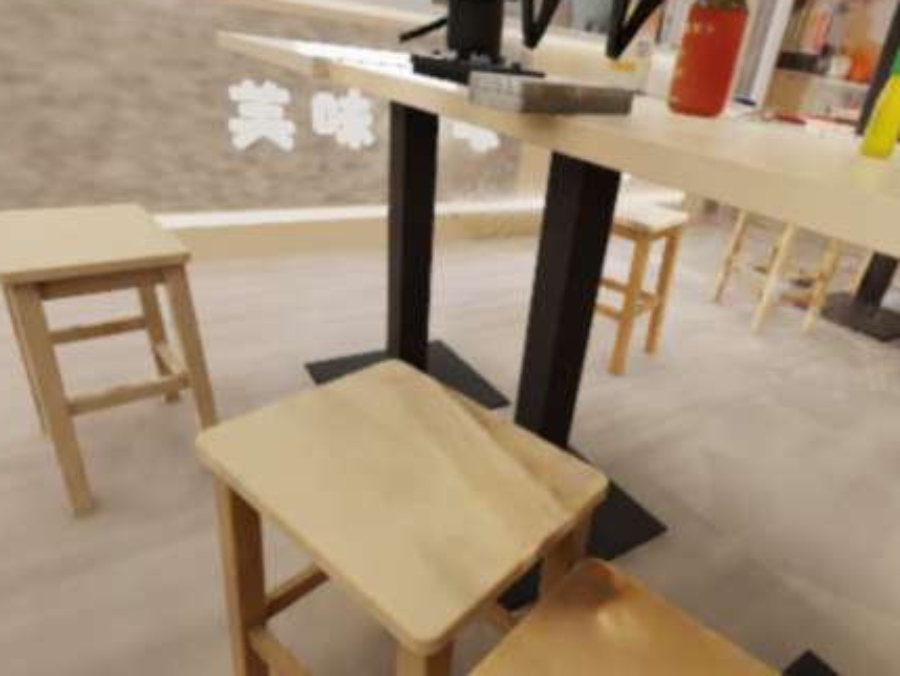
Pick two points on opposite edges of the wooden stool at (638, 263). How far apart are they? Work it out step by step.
Actual size ~ 49.8 cm
Edge pixels: (612, 373), (654, 203)
Size in the image = sqrt((654 - 612)**2 + (373 - 203)**2) = 175 px
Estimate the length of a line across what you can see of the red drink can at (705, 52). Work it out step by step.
Actual size ~ 6.2 cm
Edge pixels: (677, 46), (736, 59)
Size in the image = sqrt((736 - 677)**2 + (59 - 46)**2) = 60 px
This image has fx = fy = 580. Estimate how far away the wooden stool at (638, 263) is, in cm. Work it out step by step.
Depth = focal length * actual size / size in the image = 580 * 49.8 / 175 = 165.1 cm
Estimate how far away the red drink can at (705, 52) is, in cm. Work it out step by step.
Depth = focal length * actual size / size in the image = 580 * 6.2 / 60 = 59.9 cm
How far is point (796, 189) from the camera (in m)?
0.303
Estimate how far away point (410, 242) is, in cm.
126.4
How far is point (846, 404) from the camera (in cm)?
169.5
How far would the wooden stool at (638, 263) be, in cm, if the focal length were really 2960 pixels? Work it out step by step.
Depth = focal length * actual size / size in the image = 2960 * 49.8 / 175 = 842.3 cm
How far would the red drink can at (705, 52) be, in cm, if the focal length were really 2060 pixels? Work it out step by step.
Depth = focal length * actual size / size in the image = 2060 * 6.2 / 60 = 212.9 cm
